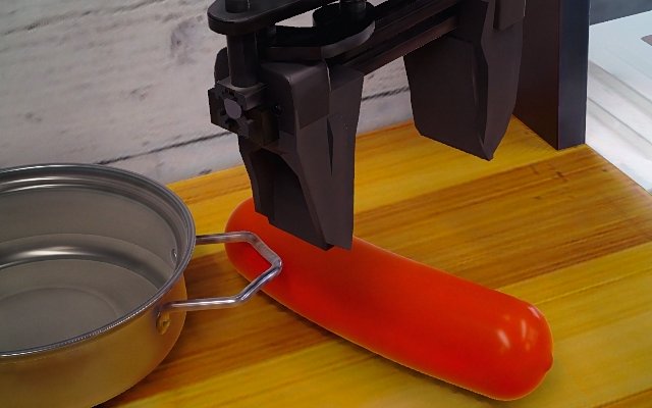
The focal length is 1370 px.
Q1. What's the distance from my viewpoint to the point at (539,194)? (in mm)
A1. 459 mm

Q2. depth check: the point at (481,53) beyond the point at (143,274)?
A2. no

Q3. Based on this photo, what's the distance between the point at (143,274) and the point at (539,194)? (in mm)
A3. 135 mm

Q4. Can you measure the point at (450,203) to the point at (420,371)? (in mm)
A4. 96 mm

